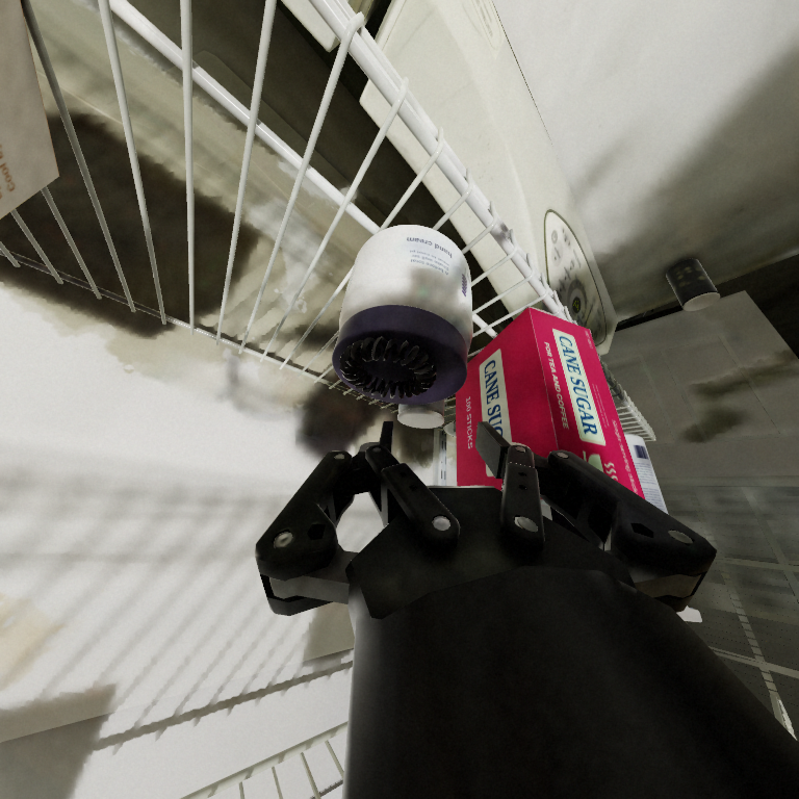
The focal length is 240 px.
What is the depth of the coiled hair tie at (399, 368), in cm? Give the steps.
Actual size ≈ 5.1 cm
Edges: (340, 360), (435, 374)
Size in the image = sqrt((435 - 340)^2 + (374 - 360)^2) = 96 px
Distance from the camera = focal length * actual size / size in the image = 240 * 5.1 / 96 = 12.8 cm
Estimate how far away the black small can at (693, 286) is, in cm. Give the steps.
Actual size ≈ 9.5 cm
Edges: (680, 262), (704, 307)
Size in the image = sqrt((704 - 680)^2 + (307 - 262)^2) = 51 px
Distance from the camera = focal length * actual size / size in the image = 240 * 9.5 / 51 = 44.7 cm
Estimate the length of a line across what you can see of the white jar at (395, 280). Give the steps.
Actual size ≈ 7.5 cm
Edges: (351, 273), (471, 294)
Size in the image = sqrt((471 - 351)^2 + (294 - 273)^2) = 122 px
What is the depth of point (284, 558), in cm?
6.8
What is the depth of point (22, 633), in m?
0.181
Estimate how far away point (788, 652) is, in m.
0.809
